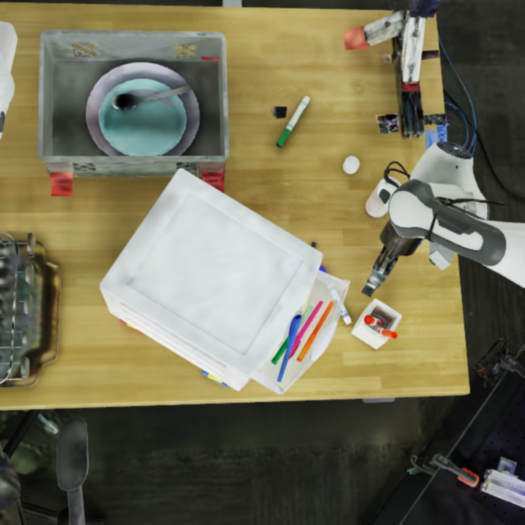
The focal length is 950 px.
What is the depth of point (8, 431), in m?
2.674
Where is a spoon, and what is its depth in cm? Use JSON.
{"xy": [126, 101], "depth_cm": 212.3}
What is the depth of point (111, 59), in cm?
214.8
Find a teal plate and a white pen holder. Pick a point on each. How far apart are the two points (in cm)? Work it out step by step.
Teal plate: pixel (153, 116), depth ~ 212.4 cm
White pen holder: pixel (385, 312), depth ~ 200.1 cm
Offset across the image ~ 66.0 cm
Depth offset = 212.4 - 200.1 = 12.3 cm
Distance = sqrt(offset across the image**2 + depth offset**2) = sqrt(66.0**2 + 12.3**2) = 67.1 cm
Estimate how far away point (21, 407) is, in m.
1.958
